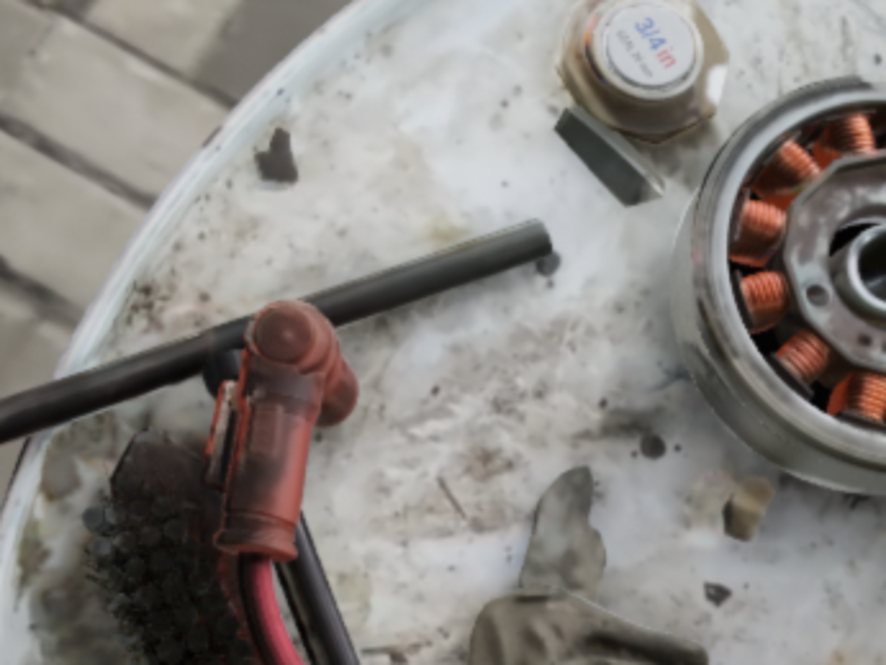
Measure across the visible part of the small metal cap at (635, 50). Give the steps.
Physical size ≈ 3.4 cm
Edges: (593, 50), (703, 50)
Size in pixels = 703 - 593 = 110 px
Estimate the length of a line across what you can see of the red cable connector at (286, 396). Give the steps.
Physical size ≈ 6.4 cm
Edges: (226, 551), (320, 312)
Size in pixels = √((320 - 226)² + (551 - 312)²) = 257 px
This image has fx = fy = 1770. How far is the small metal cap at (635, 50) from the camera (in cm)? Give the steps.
Distance = focal length · physical size / size in pixels = 1770 · 3.4 / 110 = 54.7 cm
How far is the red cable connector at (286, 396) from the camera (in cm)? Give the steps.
Distance = focal length · physical size / size in pixels = 1770 · 6.4 / 257 = 44.1 cm
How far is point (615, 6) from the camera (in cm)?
53.8
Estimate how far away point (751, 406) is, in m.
0.470
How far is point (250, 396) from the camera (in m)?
0.445
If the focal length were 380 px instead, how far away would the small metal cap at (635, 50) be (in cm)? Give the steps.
Distance = focal length · physical size / size in pixels = 380 · 3.4 / 110 = 11.7 cm
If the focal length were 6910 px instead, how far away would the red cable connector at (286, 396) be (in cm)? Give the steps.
Distance = focal length · physical size / size in pixels = 6910 · 6.4 / 257 = 172.1 cm
